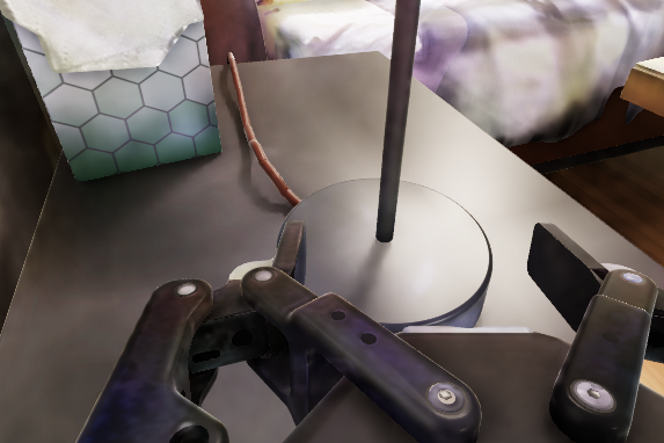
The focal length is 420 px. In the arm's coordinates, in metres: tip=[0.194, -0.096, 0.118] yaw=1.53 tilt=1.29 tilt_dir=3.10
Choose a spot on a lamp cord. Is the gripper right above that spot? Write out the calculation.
Lamp cord: pixel (290, 195)
Going straight down, the gripper lands at: (402, 299)
Offset right in the picture ≈ -0.064 m
Offset up in the picture ≈ 0.106 m
Picture right, in the arm's axes = (cos(yaw), sin(yaw)) = (cos(1.53), sin(1.53)) = (0.041, 0.999)
Picture up, in the arm's axes = (-sin(yaw), cos(yaw)) = (-0.999, 0.041)
Move = offset right * picture right + offset up * picture up = -0.064 * (0.041, 0.999) + 0.106 * (-0.999, 0.041) = (-0.109, -0.060) m
New position = tip + move = (0.194, -0.096) + (-0.109, -0.060) = (0.085, -0.156) m
Distance to move = sqrt((-0.109)^2 + (-0.060)^2) = 0.124 m
Lined up (within 0.02 m)? 0.124 >= 0.02, so no
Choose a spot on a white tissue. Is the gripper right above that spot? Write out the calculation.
White tissue: pixel (53, 1)
Going straight down, the gripper lands at: (402, 299)
Offset right in the picture ≈ -0.195 m
Offset up in the picture ≈ 0.130 m
Picture right, in the arm's axes = (cos(yaw), sin(yaw)) = (cos(1.53), sin(1.53)) = (0.041, 0.999)
Picture up, in the arm's axes = (-sin(yaw), cos(yaw)) = (-0.999, 0.041)
Move = offset right * picture right + offset up * picture up = -0.195 * (0.041, 0.999) + 0.130 * (-0.999, 0.041) = (-0.138, -0.189) m
New position = tip + move = (0.194, -0.096) + (-0.138, -0.189) = (0.056, -0.285) m
Distance to move = sqrt((-0.138)^2 + (-0.189)^2) = 0.234 m
Lined up (within 0.02 m)? 0.234 >= 0.02, so no
